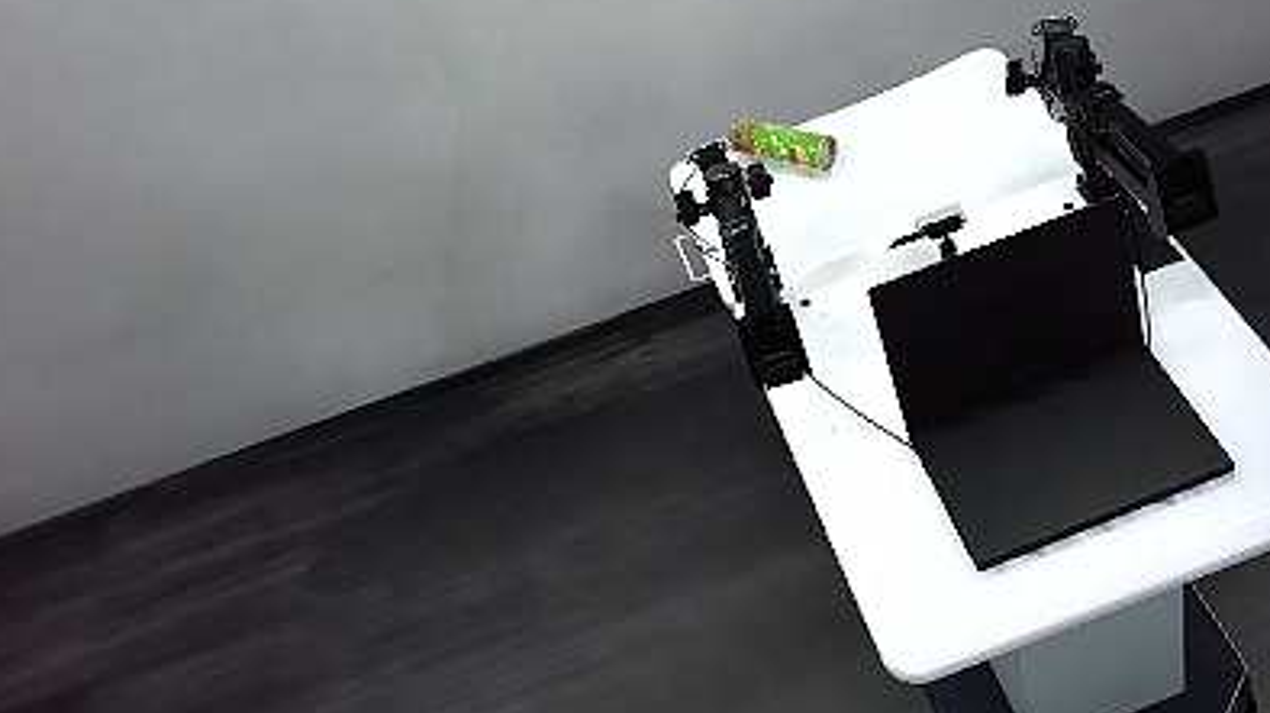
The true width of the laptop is 0.38 m.
